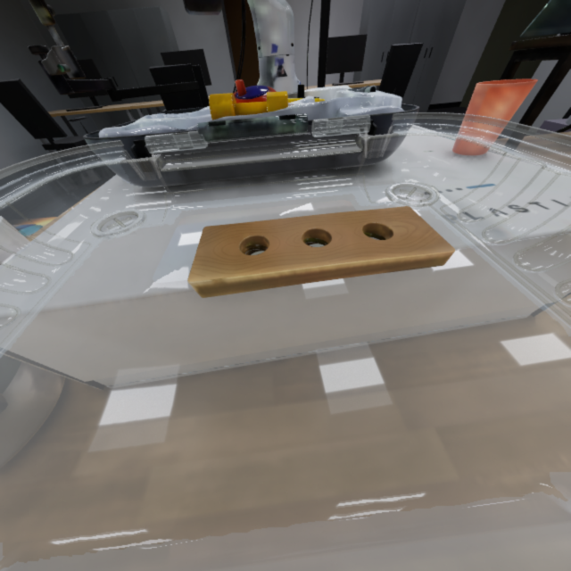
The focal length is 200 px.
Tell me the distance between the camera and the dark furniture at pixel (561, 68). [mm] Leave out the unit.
413
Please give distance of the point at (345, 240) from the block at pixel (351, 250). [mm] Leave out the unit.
7
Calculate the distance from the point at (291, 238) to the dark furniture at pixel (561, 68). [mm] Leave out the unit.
792
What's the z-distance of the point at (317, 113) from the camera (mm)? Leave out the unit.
163
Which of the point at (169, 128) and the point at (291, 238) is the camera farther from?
point at (169, 128)
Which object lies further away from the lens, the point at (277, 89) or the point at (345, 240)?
point at (277, 89)
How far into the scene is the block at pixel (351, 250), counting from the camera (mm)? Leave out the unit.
87
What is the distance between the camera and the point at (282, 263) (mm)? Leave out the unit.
84
